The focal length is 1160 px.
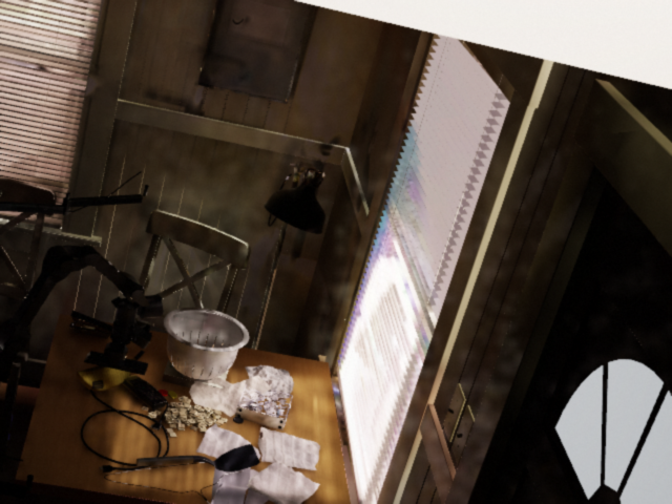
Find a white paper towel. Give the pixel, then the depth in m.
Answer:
(214,401), 3.517 m

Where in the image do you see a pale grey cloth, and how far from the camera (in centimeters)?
(235, 495), 310.7 centimeters

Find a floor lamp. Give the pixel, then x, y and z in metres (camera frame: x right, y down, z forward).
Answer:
[300,211], at (-0.110, -0.126, 3.632)

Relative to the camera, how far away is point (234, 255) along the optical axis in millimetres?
4241

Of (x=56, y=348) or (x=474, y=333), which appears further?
(x=56, y=348)

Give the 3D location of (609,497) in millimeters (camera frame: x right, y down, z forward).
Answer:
(441, 395, 1873)

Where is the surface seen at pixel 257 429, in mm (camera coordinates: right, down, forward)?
(-233, 530, 3461)

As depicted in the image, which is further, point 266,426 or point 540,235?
point 266,426

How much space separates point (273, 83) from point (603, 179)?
2.319 metres

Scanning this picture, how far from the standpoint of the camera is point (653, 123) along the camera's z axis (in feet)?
6.328

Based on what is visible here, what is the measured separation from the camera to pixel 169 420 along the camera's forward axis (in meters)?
3.371

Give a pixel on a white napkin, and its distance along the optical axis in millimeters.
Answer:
(275, 446), 3390 millimeters

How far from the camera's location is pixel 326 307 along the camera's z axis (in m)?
4.251

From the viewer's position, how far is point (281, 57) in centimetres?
420.0

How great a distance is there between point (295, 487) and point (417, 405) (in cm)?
55.3

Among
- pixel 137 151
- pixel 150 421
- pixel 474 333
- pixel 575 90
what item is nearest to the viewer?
pixel 575 90

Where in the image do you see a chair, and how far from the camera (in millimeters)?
(242, 251), 4227 millimeters

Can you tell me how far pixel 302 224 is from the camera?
3.638m

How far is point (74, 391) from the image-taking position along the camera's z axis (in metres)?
3.398

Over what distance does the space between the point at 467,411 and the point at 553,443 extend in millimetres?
436

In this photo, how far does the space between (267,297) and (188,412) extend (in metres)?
1.000

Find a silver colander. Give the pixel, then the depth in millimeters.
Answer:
(190, 361), 3491 millimeters

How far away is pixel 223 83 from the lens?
13.843 ft
